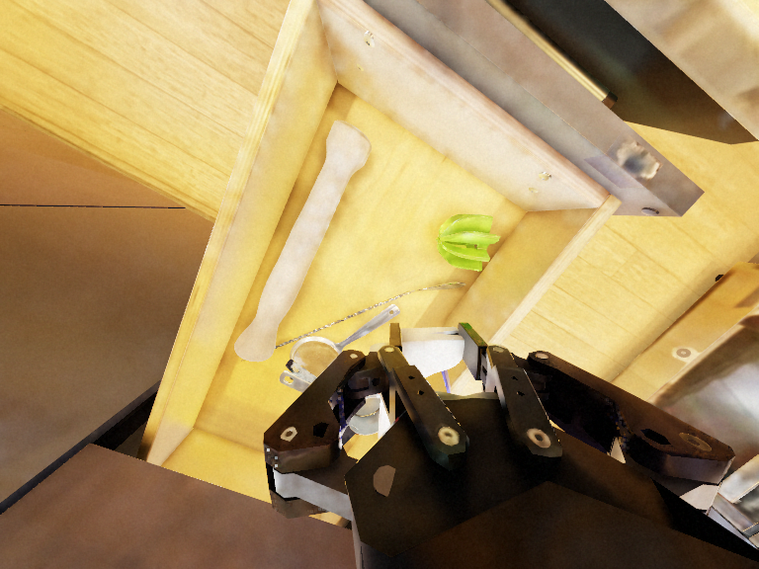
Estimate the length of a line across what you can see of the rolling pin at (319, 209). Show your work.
Real span ≈ 27.3 cm
Endpoints: (251, 361), (356, 127)
Span in the image = sqrt((356 - 251)^2 + (361 - 127)^2) = 256 px
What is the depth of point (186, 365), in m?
0.225
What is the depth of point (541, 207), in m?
0.226
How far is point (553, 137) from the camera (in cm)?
15.0
